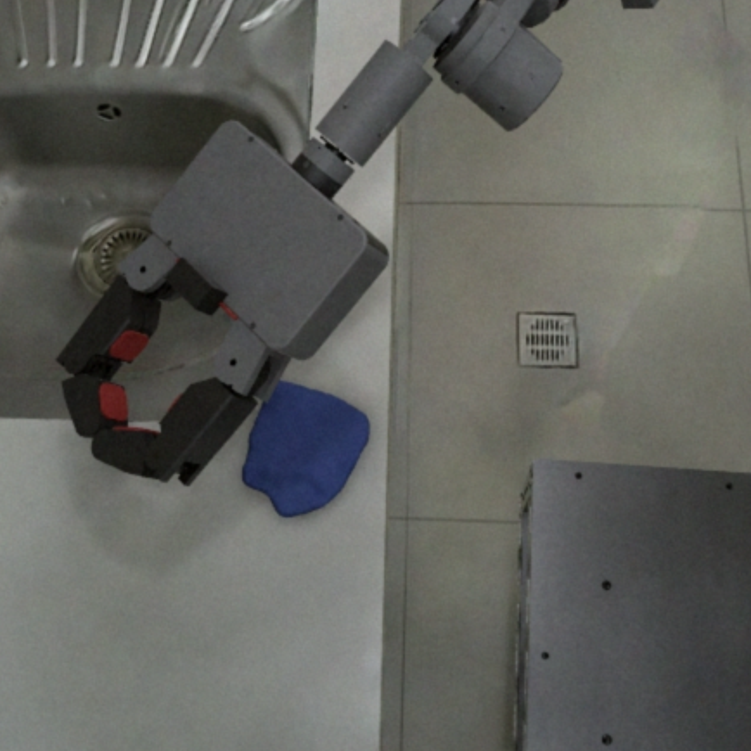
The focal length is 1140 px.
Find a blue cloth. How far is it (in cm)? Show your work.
Location: (322, 426)
Edge pixels: (271, 504), (330, 394)
Size in pixels = √((330 − 271)² + (504 − 394)²) = 125 px
Real size ≈ 11.2 cm
Distance = focal length × real size ÷ size in pixels = 1140 × 11.2 ÷ 125 = 102.1 cm
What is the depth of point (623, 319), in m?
2.045
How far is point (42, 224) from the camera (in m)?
1.304
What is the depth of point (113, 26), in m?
1.229
